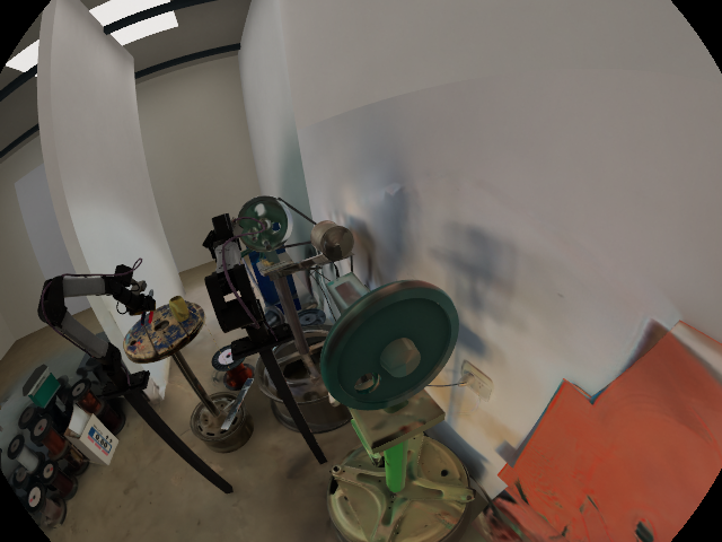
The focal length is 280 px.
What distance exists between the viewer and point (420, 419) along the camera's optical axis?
500 mm

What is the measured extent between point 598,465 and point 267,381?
1494mm

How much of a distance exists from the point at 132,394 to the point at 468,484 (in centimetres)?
124.3

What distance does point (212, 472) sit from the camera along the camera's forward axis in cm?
96.5

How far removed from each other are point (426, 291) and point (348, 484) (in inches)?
35.44

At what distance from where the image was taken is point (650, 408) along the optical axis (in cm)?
27.3

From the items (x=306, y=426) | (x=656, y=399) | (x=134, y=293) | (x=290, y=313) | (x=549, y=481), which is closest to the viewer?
(x=656, y=399)

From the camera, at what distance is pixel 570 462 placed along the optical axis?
17.47 inches

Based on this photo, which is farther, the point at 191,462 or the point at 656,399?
the point at 191,462

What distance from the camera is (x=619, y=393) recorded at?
339 millimetres

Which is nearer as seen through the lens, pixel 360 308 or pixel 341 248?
pixel 360 308

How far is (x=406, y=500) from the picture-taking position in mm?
743

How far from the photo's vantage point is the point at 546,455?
20.28 inches

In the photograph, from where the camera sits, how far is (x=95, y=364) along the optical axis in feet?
4.58

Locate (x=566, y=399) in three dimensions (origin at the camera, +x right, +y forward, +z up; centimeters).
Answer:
(44.9, 46.0, -27.9)

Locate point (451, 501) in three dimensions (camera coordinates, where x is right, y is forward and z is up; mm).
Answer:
(313, 714, -794)

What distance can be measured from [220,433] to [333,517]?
33.45 inches
